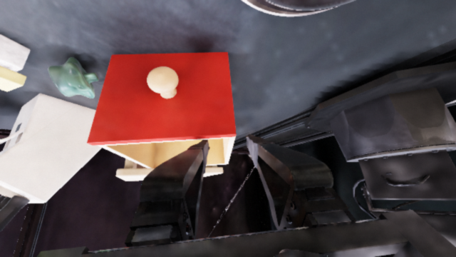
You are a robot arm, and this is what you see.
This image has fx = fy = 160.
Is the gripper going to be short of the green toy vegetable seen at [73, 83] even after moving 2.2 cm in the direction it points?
yes
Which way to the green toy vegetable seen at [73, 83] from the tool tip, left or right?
Left, no doubt.
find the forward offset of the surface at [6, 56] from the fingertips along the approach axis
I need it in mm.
I'd say 34 mm.
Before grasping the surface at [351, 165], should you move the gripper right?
yes
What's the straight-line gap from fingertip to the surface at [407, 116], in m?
It's 0.23 m.
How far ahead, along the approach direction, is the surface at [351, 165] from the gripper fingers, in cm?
I'd say 14 cm.
